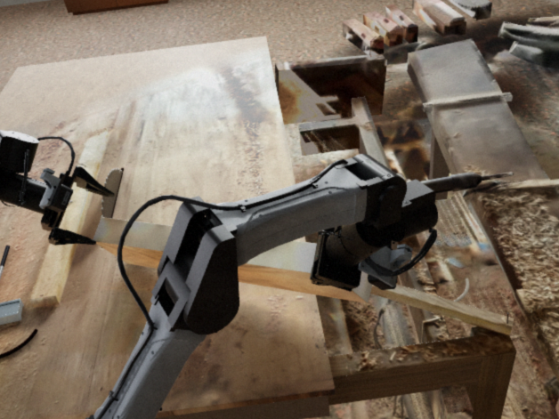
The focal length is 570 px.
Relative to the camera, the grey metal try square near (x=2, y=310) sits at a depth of 110.4cm.
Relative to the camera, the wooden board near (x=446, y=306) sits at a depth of 103.7cm.
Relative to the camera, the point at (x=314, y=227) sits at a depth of 66.5cm.
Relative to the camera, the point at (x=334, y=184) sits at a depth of 66.8cm.
